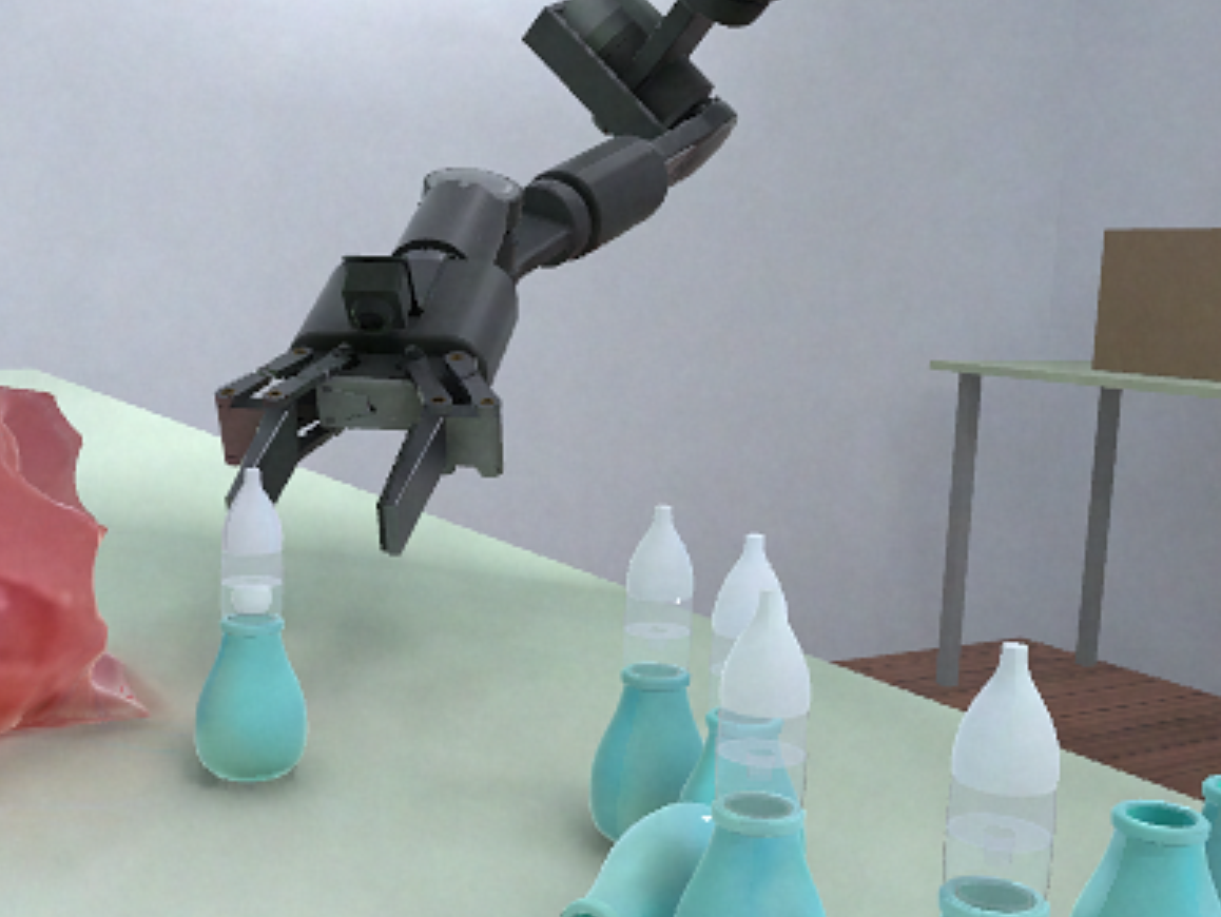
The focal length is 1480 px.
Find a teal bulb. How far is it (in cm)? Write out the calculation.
Pixel: (235, 735)
Opposite edges: (251, 623), (251, 781)
Apparent size = 781 - 623 = 158 px
True size: about 5.1 cm
Depth = focal length * true size / apparent size = 1480 * 5.1 / 158 = 47.8 cm
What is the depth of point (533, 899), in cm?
40.2
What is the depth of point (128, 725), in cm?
53.9
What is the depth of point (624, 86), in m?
1.046
